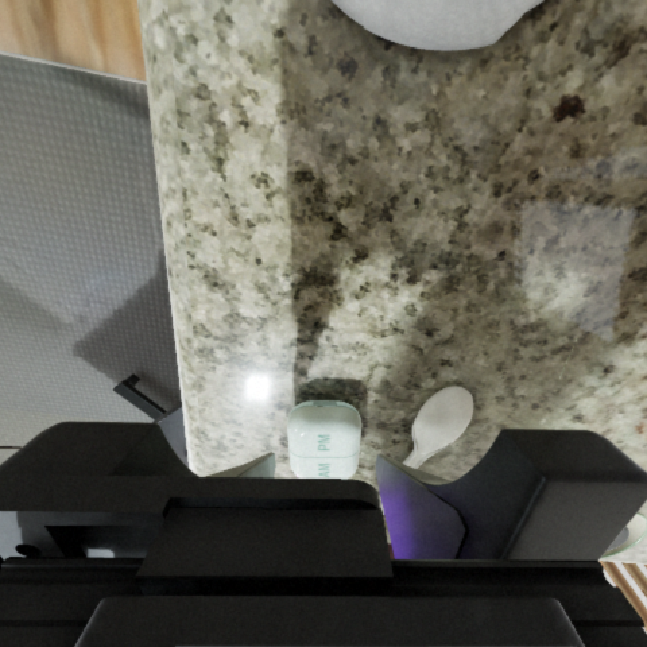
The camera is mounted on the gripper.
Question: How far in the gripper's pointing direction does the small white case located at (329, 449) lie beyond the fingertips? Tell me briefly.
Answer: 0.8cm from the fingertips.

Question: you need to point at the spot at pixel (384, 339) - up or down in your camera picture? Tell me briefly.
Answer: Up in the wrist-cam view.

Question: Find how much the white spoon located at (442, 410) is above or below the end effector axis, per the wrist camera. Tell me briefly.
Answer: Go 1.7cm up.

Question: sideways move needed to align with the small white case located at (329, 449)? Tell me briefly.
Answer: Looks like 0.2cm right.

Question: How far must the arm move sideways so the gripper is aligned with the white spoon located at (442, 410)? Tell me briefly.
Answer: Probably 7.0cm right.

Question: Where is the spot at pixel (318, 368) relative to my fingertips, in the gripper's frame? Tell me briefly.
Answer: You'd move 0.4cm left, 4.1cm up and 2.9cm forward.

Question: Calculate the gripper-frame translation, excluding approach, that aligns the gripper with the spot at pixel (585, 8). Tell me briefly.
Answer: 9.1cm right and 19.2cm up.

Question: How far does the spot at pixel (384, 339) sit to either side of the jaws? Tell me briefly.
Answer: About 3.3cm right.

